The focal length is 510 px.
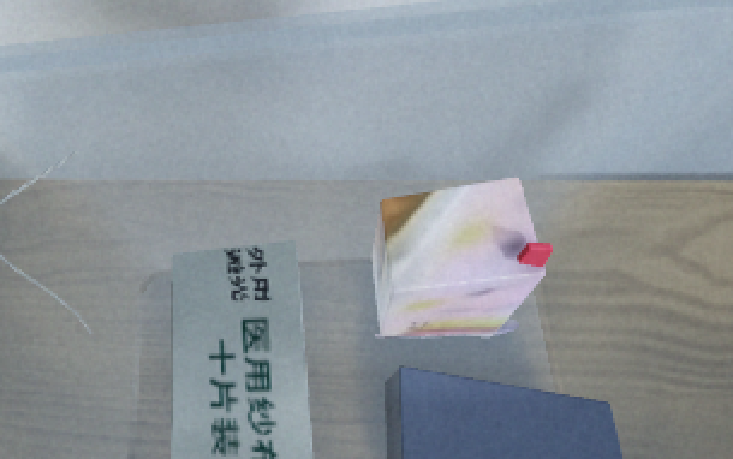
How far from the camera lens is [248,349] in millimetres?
179

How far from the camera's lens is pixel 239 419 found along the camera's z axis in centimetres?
16.8

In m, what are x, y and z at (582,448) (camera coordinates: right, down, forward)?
(0.073, 0.079, 0.194)

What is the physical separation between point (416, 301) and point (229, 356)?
0.074 meters

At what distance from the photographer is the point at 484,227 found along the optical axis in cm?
20.1

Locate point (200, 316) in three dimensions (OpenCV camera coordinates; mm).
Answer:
(-65, 34, 182)

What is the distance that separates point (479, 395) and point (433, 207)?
73mm

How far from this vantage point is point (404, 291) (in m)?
0.192

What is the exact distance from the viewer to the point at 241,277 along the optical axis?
0.623 feet

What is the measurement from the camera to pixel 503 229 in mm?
200

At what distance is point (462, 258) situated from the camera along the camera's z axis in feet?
0.640

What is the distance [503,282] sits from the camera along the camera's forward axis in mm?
192

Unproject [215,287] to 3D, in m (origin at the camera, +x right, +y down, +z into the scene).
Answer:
(-0.060, 0.023, 0.187)

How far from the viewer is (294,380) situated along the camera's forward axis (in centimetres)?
17.6
